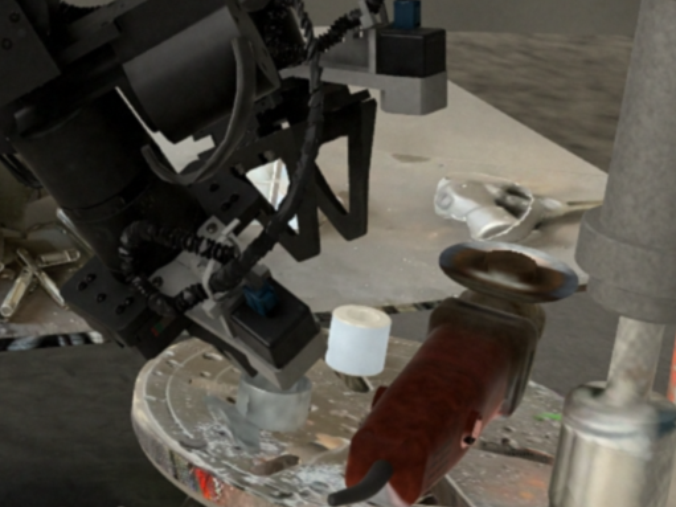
Question: Depth estimate for the grey metal casting at (478, 196), please. I need it in metres.
Answer: It's about 2.40m away.

Question: Depth estimate for the red angle grinder at (394, 466), please. I need it in metres.
Answer: It's about 1.39m away.

Question: Depth estimate for the spot at (290, 140), please. I need it in metres.
Answer: It's about 1.51m away.

Question: Depth estimate for the white cylinder at (367, 327), please. I need it in metres.
Answer: It's about 1.56m away.

Question: Depth estimate for the spot at (454, 367), please. I need it in metres.
Answer: It's about 1.46m away.

Question: Depth estimate for the spot at (69, 65), please. I need it in metres.
Answer: It's about 1.31m away.

